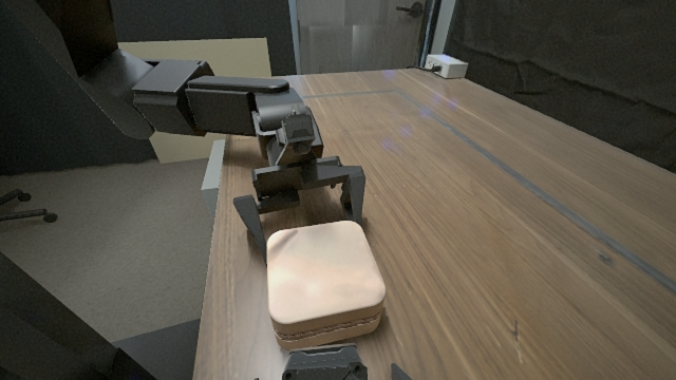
range to the white power box at [454, 72] (cm): 86
camera depth of the point at [588, 259] (cm): 31
lens-to-pale pink box at [315, 276] distance (cm): 23
measured depth of the point at [157, 336] (cm): 82
the point at [556, 146] distance from lens (cm): 52
the point at [260, 93] depth from viewpoint (cm): 38
